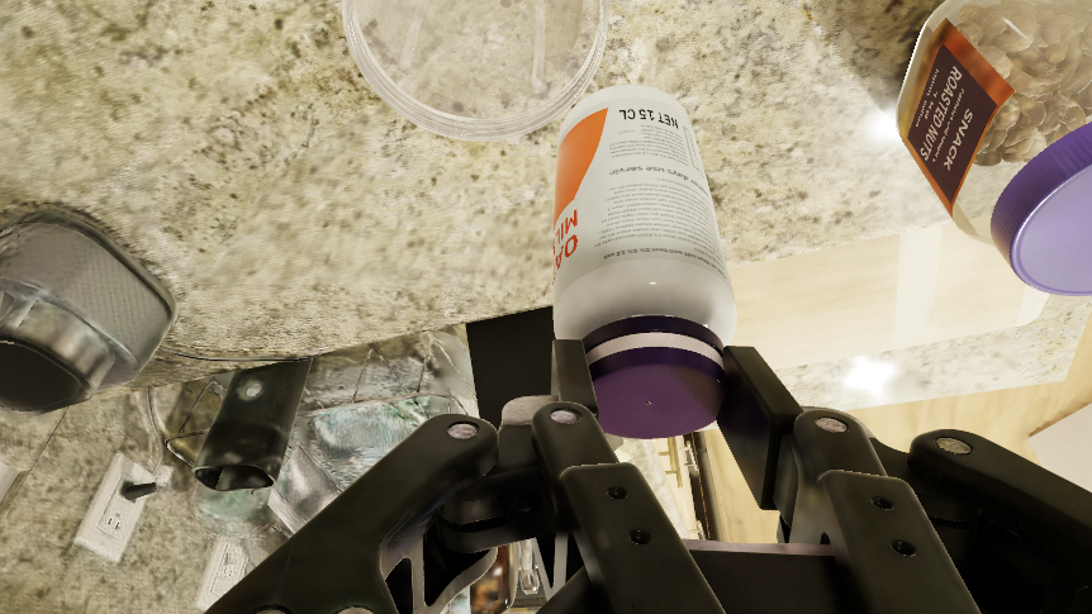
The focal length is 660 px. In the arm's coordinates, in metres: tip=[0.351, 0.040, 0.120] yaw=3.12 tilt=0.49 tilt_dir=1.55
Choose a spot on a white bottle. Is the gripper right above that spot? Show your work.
White bottle: at (609, 177)
Going straight down, the gripper lands at: (622, 156)
Gap right in the picture ≈ -0.010 m
Gap up in the picture ≈ 0.025 m (as if seen from straight overhead; perspective puts the point's pixel below the landing spot)
Picture right, in the arm's axes = (cos(yaw), sin(yaw)) = (cos(3.12), sin(3.12)) = (-1.000, 0.022)
Picture up, in the arm's axes = (-sin(yaw), cos(yaw)) = (-0.022, -1.000)
Move = gap right * picture right + gap up * picture up = -0.010 * (-1.000, 0.022) + 0.025 * (-0.022, -1.000) = (0.009, -0.025) m
Goal = tip + move = (0.351, 0.040) + (0.009, -0.025) = (0.360, 0.015) m
Length of the move = sqrt(0.009^2 + (-0.025)^2) = 0.027 m
Lined up (within 0.02 m)? 0.027 >= 0.02, so no
